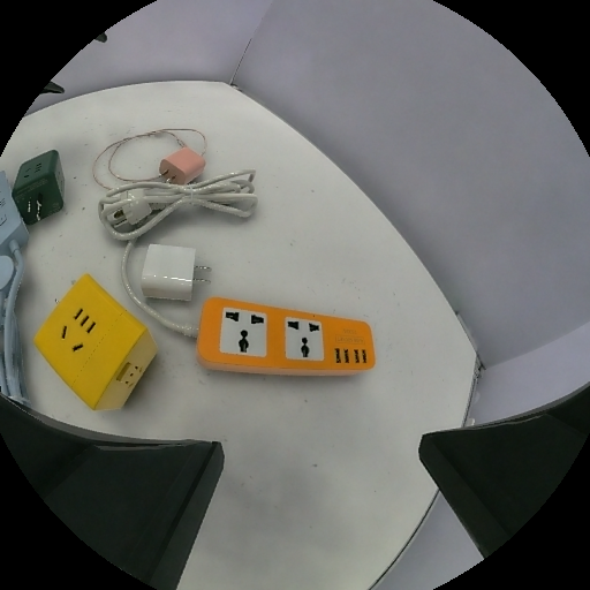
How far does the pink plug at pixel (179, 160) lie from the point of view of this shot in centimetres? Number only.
20.6
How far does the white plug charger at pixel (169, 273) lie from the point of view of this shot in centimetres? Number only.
15.4
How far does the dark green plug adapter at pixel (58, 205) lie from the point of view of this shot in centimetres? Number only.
13.0
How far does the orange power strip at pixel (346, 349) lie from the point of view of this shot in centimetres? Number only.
19.5
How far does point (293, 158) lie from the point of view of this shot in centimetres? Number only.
37.3
